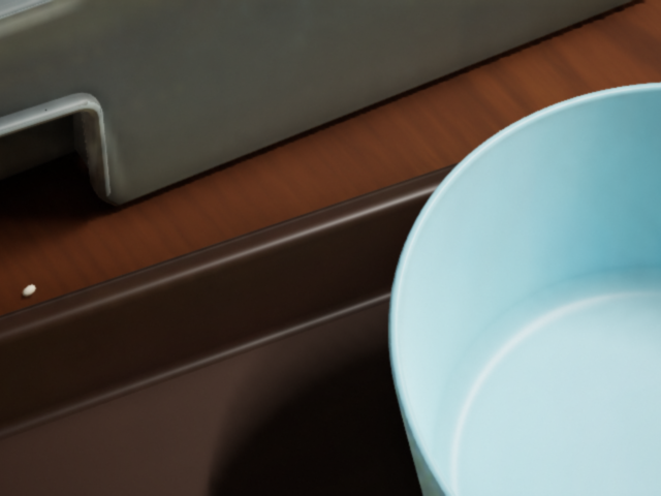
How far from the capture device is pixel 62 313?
31.2 cm

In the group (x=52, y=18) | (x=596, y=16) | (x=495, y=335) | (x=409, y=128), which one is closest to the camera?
(x=52, y=18)

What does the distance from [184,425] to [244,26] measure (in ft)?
0.257

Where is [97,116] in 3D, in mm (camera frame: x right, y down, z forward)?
(-44, -25, 326)

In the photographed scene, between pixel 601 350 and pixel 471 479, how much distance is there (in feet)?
0.131

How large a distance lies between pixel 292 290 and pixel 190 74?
0.154ft

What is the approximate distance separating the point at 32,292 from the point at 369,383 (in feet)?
0.227

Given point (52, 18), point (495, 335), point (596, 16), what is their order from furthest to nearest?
point (596, 16) > point (495, 335) > point (52, 18)

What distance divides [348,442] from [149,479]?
0.037 metres

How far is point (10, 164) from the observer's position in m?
0.352

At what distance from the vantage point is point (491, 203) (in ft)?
1.014

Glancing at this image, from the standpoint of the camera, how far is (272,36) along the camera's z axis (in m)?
0.341

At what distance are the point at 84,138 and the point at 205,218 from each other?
1.16 inches

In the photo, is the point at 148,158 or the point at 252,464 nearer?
the point at 252,464

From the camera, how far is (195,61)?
33.4cm

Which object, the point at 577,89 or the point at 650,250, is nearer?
the point at 650,250

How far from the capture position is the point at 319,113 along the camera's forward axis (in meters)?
0.367

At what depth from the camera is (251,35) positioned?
33.8 cm

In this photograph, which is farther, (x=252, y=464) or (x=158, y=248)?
(x=158, y=248)

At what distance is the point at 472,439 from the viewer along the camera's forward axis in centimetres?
31.6

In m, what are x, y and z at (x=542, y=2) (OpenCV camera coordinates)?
(0.047, -0.054, 0.383)

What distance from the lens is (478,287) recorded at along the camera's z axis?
318mm

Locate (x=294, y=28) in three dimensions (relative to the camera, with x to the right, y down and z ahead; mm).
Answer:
(-7, -44, 343)
